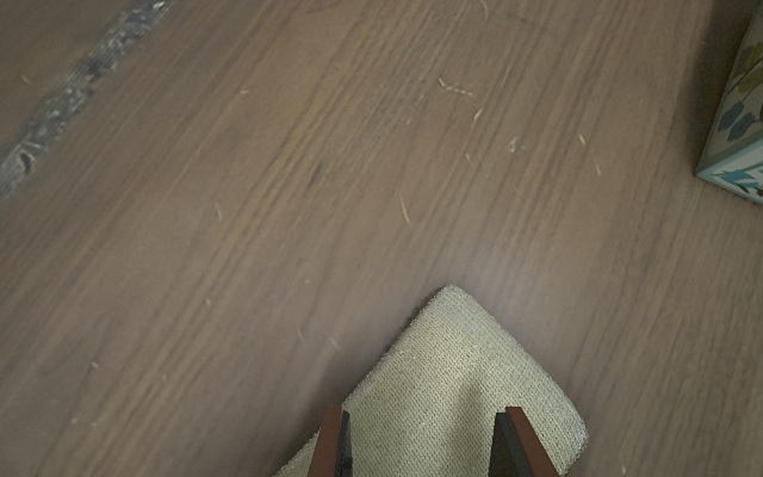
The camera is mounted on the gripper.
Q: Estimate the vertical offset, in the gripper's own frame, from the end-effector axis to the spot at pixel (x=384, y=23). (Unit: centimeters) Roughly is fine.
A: 13 centimeters up.
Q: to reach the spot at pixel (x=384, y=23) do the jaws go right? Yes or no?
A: No.
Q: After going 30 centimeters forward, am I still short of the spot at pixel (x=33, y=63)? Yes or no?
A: No.
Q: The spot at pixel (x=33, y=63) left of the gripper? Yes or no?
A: Yes.
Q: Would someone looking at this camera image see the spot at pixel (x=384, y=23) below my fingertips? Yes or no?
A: No.
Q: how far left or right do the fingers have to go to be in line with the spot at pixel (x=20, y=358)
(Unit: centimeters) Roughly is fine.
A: 17 centimeters left.
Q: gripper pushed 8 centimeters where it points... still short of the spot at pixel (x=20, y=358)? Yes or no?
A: No.
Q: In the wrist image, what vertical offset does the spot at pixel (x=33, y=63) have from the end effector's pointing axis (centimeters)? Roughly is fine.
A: 11 centimeters up.
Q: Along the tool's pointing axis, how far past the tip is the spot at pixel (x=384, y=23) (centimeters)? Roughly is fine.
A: About 16 centimeters.
